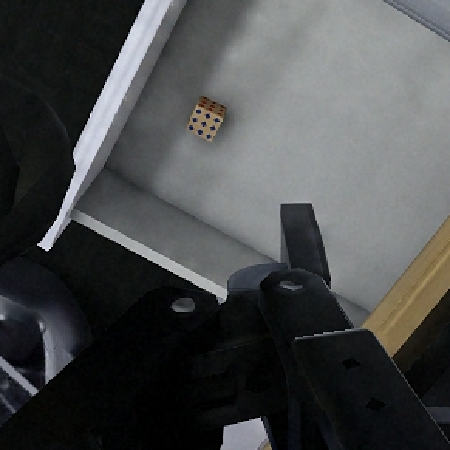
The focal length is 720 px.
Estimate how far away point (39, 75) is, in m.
1.489
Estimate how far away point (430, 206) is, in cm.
72.7
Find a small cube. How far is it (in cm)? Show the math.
Location: (211, 110)
Edges: (198, 135), (214, 102)
Size in pixels = √((214 − 198)² + (135 − 102)²) = 37 px
True size ≈ 3.7 cm
Distance from the camera = focal length × true size / size in pixels = 720 × 3.7 / 37 = 72.0 cm
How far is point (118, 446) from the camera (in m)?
0.095
